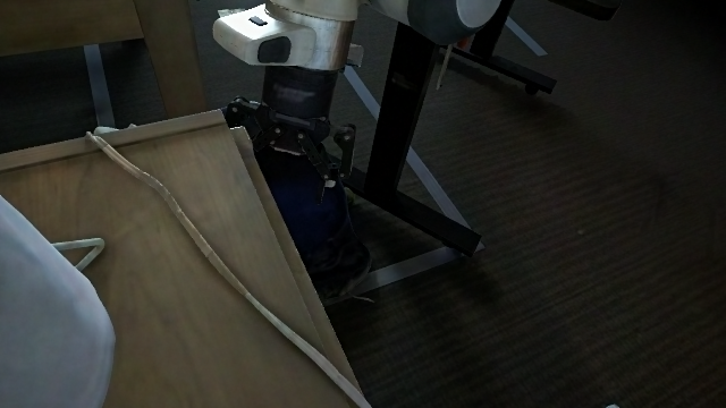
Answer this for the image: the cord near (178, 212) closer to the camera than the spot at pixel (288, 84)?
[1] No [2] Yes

[2] Yes

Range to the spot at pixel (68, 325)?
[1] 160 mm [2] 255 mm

[1] 160 mm

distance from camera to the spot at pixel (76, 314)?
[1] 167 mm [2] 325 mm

[1] 167 mm

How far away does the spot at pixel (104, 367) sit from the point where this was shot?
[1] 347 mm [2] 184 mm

[2] 184 mm

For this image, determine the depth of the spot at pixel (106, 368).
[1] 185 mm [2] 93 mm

[1] 185 mm

